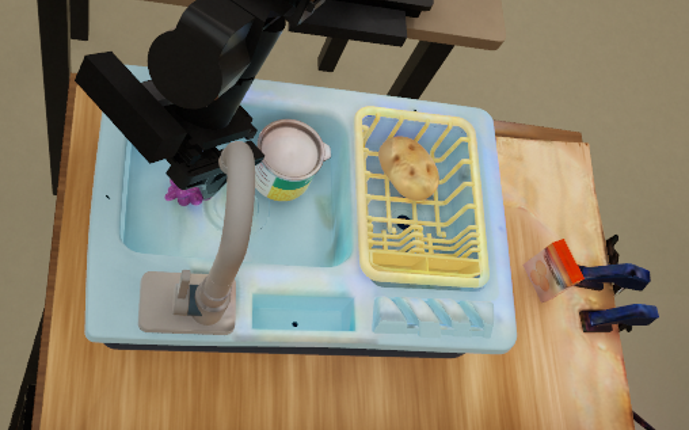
For this image, determine the depth of point (95, 292). 0.690 meters
The yellow dish rack at (446, 263) vs the gray faucet spout at (194, 304), which is nearer the lens? the gray faucet spout
What distance is point (155, 140) from the camera at? 0.600 meters
hey which is further back, point (392, 232) or point (225, 271) point (392, 232)
What depth does the camera see point (172, 35) at? 0.569 meters
